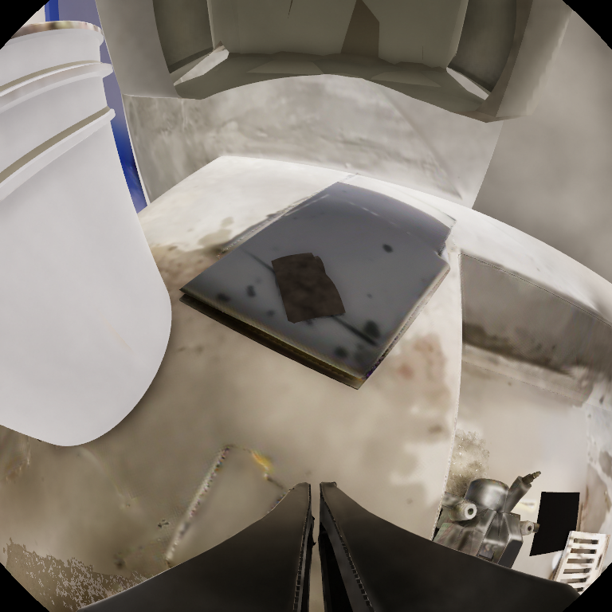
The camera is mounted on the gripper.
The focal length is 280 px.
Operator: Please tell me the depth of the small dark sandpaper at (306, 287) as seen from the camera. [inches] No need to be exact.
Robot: About 7 inches
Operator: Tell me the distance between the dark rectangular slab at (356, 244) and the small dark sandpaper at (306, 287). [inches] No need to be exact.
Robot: About 3 inches
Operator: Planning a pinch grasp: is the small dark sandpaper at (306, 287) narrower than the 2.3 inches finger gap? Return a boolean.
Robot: True
